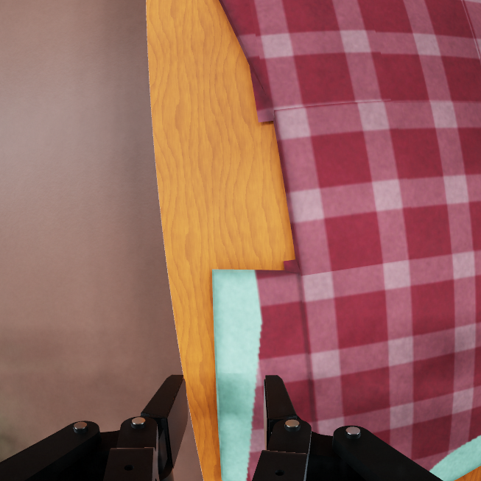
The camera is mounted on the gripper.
(1) Must the jaws be moved left so they line up with the point at x=76, y=35? Write 1 for yes and 0 for no.
Solution: 1
(2) How far forward until the jaws are level with the point at x=76, y=35?
Solution: 12.9 cm
(3) How far do I shift left or right to line up with the point at x=270, y=9?
Solution: 2.1 cm to the right
